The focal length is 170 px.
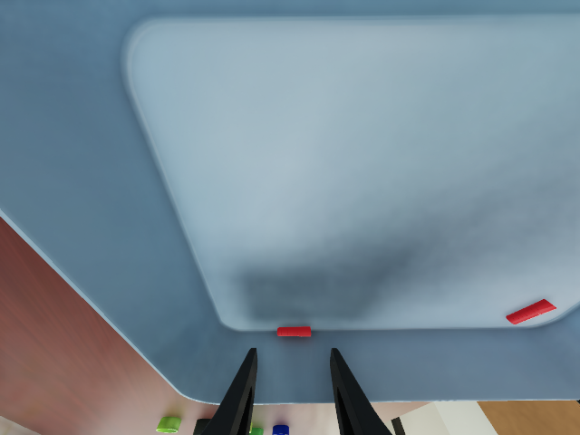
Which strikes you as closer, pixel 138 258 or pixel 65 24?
pixel 65 24

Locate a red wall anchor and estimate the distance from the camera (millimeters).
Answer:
[288, 331], 129 millimeters

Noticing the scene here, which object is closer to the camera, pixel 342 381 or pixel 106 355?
pixel 342 381

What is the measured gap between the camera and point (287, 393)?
10.9 centimetres

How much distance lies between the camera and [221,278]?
104 mm

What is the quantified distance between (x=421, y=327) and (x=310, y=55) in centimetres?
18.4

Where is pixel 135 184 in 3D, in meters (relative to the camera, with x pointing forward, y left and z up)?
(0.061, 0.055, 0.012)

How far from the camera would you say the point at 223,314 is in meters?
0.124

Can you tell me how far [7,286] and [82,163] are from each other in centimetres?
15.0

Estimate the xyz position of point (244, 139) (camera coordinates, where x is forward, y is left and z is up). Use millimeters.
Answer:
(65, 17, 29)

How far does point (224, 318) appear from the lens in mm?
126

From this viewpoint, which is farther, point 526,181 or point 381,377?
point 381,377

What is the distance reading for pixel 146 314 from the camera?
71 mm

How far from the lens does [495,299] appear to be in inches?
4.60

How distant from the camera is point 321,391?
11.0 cm

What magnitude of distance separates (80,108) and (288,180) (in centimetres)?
6.3

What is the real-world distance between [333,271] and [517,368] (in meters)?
0.147

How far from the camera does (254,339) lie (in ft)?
0.428

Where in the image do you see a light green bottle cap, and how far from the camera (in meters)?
[169, 426], 0.262 meters
